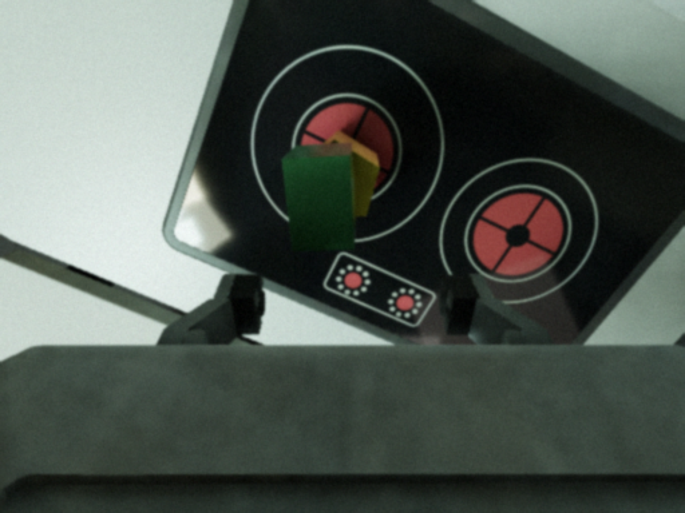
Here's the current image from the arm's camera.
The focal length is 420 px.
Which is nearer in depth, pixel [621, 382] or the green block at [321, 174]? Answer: pixel [621, 382]
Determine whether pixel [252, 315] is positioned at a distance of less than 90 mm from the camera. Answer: no
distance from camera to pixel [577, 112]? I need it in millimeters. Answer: 220 mm
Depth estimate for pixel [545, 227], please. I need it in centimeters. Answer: 24.5 cm
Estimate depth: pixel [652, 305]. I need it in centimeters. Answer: 26.5 cm
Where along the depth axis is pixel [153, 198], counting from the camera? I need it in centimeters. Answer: 25.2 cm
